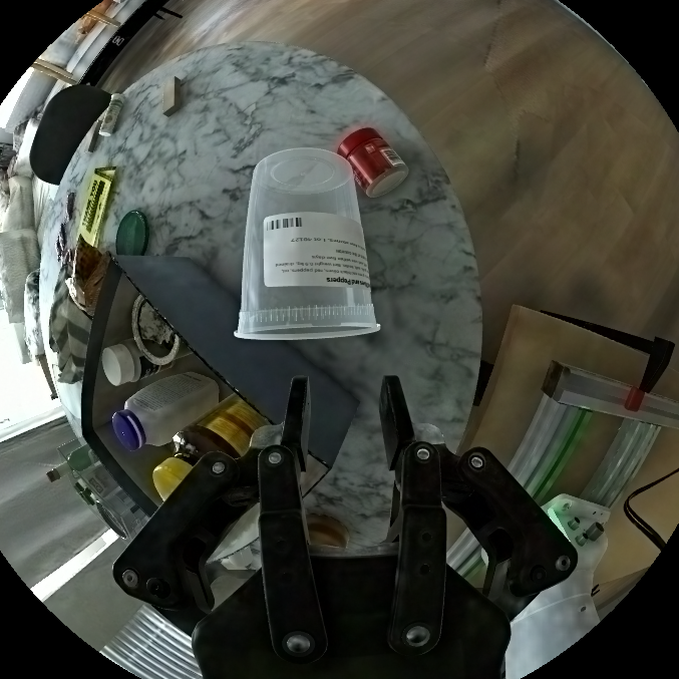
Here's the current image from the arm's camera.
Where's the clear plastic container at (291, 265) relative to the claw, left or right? Left
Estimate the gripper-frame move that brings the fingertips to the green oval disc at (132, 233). Left: 29.9 cm, then up: 4.4 cm, then forward: 25.2 cm
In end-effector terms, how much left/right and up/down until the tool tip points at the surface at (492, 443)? Right: 19.3 cm, then down: 17.6 cm
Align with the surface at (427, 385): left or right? Right
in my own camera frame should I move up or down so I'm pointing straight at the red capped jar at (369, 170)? Up
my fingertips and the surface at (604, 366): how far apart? 35.4 cm
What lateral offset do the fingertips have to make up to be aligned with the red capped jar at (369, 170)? Right: 2.5 cm
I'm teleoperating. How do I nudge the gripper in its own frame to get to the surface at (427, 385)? Right: 9.0 cm, then down: 9.4 cm, then forward: 9.9 cm
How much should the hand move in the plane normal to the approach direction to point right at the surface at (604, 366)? Right: 34.0 cm, then down: 6.8 cm
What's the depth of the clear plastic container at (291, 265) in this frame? 16.7 cm
